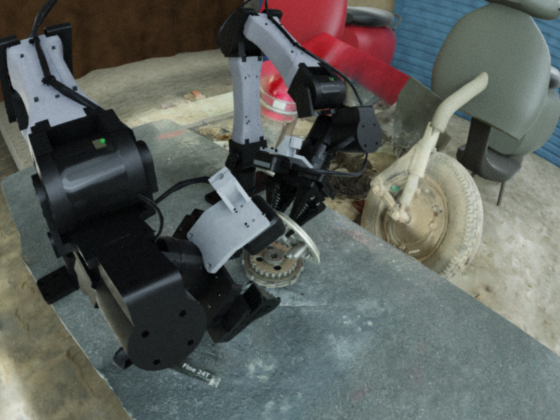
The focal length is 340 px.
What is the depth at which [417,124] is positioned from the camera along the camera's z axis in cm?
112.5

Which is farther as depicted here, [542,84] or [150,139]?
[150,139]

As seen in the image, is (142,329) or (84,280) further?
(84,280)

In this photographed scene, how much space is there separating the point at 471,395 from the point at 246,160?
0.654 meters

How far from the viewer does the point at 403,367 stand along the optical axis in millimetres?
493

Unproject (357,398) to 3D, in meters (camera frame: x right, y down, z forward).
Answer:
(0.120, 0.278, 0.444)

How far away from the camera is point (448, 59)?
0.959 m

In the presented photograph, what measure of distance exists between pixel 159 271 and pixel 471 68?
1.101m

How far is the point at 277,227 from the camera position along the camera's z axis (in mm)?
291

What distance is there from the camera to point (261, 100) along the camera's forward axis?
1.149m

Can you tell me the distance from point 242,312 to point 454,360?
440 millimetres

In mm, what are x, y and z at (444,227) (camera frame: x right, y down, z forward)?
(443, 41, 842)

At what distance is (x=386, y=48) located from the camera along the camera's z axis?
5.893 ft

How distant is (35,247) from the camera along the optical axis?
0.617 meters

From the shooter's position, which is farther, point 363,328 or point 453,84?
point 453,84

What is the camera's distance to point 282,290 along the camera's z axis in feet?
1.997

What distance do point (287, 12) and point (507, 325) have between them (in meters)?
1.320
